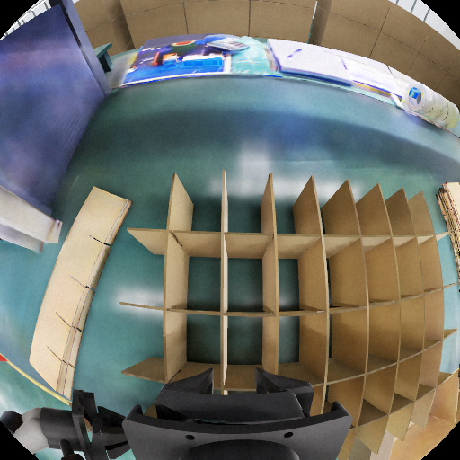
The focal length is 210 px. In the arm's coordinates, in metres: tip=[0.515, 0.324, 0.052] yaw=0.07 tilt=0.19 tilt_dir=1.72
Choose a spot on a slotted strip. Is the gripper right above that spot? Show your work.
Slotted strip: at (79, 249)
Where the gripper would land: (234, 342)
Gap right in the image ≈ -0.284 m
Gap up in the image ≈ 0.136 m
Image right, in the arm's axes = (cos(yaw), sin(yaw)) = (cos(0.07), sin(0.07)) = (0.998, 0.070)
Image up, in the arm's axes = (-sin(yaw), cos(yaw)) = (-0.070, 0.998)
Move = gap right × image right + gap up × image up = -0.284 × (0.998, 0.070) + 0.136 × (-0.070, 0.998) = (-0.293, 0.116) m
New position = tip + move = (0.515, 0.324) + (-0.293, 0.116) = (0.222, 0.440) m
Distance to move = √((-0.293)² + 0.116²) = 0.315 m
Lined up (within 0.02 m)? 0.315 ≥ 0.02, so no
